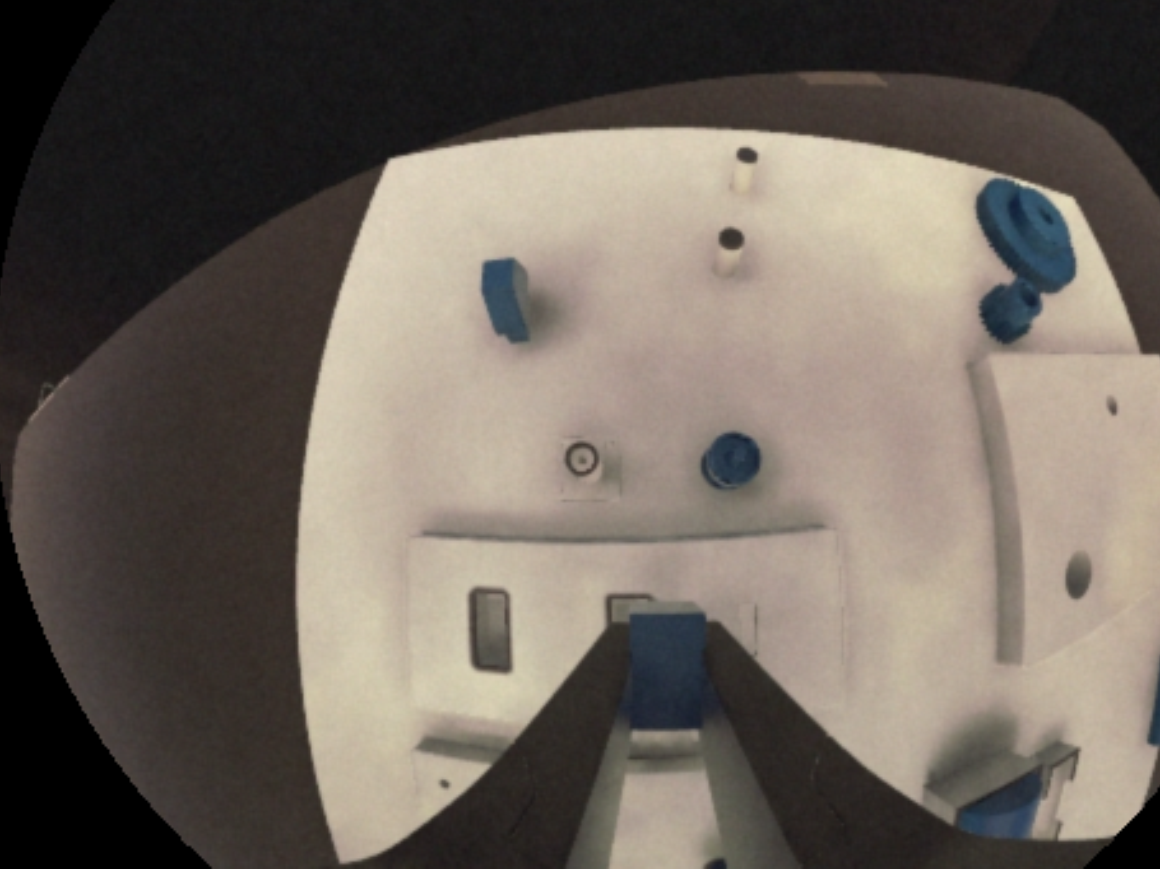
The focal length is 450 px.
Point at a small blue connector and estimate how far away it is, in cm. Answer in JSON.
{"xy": [725, 454], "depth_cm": 11.0}
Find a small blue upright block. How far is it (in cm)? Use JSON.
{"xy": [503, 301], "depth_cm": 11.6}
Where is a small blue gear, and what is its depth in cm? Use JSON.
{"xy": [1008, 301], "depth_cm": 12.6}
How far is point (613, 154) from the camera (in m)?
0.165
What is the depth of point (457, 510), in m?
0.117
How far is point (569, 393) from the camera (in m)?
0.130
